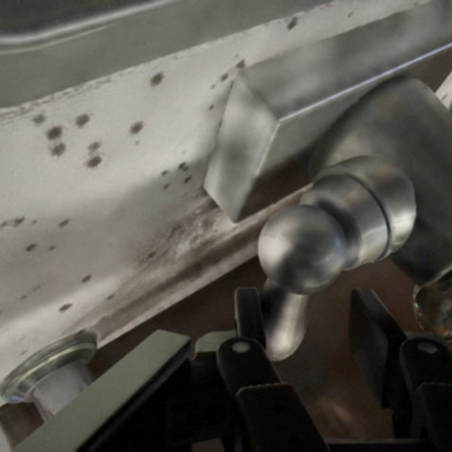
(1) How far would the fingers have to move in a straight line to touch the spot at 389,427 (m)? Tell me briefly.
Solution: Around 0.128m, I'd say.
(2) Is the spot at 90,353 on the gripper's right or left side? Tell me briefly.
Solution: Left, no doubt.
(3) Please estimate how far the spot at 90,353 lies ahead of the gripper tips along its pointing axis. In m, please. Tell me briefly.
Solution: 0.041m or so.
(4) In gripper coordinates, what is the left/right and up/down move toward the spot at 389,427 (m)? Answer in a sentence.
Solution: Go 0.059m to the right and 0.097m down.
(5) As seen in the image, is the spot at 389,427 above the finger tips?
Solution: No.
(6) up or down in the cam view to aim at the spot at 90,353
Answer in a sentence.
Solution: Go down.
